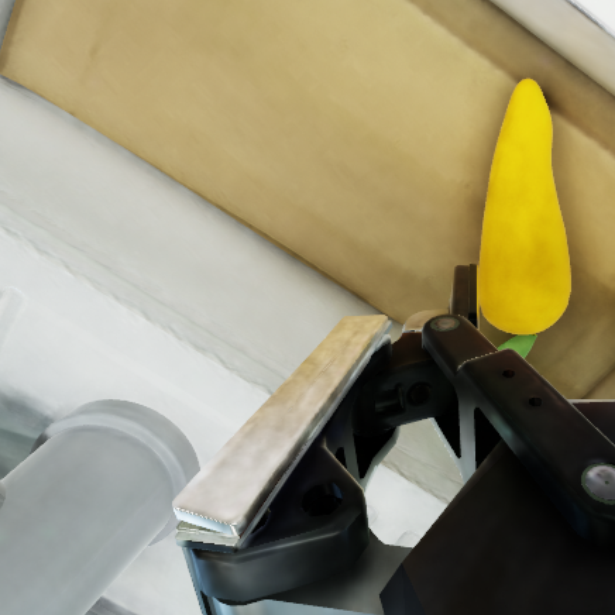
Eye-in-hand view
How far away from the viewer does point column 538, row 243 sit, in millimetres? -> 182 millimetres.
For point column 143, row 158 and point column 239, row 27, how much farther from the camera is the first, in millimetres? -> About 52 millimetres further away.
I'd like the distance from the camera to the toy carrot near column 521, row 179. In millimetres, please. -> Looks like 176 millimetres.
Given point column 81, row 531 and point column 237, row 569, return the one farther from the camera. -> Point column 81, row 531 is farther.
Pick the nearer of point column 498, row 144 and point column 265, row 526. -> Point column 265, row 526, I think.
